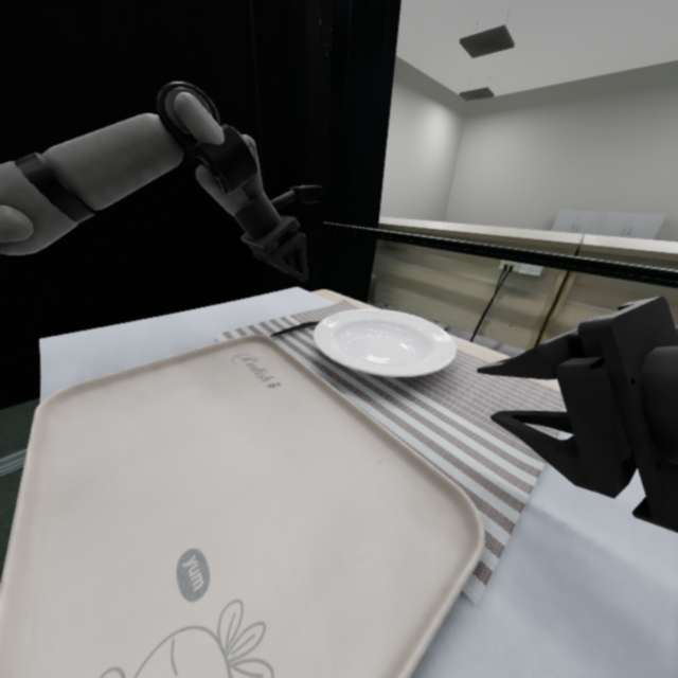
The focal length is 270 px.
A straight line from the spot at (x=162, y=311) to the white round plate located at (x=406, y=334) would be 1401 millimeters long.
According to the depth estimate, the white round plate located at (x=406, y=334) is 453 millimeters from the camera.
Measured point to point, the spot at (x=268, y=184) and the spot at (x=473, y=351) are 1576 millimeters apart.
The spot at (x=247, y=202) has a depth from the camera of 369 millimeters.
